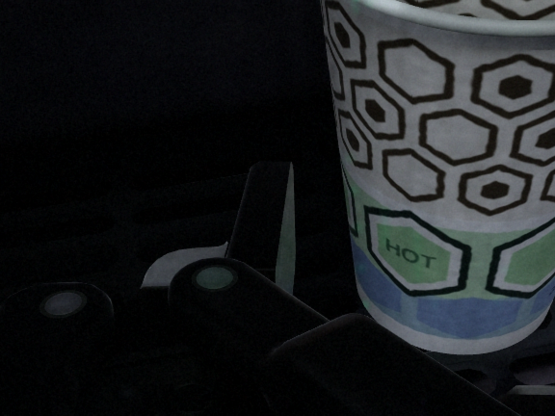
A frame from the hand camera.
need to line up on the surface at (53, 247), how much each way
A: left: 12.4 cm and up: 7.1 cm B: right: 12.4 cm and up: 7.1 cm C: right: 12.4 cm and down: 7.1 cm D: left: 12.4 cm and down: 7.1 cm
D
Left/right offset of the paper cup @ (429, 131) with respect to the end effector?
left: 1.5 cm
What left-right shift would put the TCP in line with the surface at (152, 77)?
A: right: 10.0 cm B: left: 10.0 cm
B
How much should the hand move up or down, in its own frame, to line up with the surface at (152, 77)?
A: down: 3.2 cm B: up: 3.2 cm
A
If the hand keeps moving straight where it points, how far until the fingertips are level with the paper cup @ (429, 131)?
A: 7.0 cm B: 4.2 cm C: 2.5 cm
C
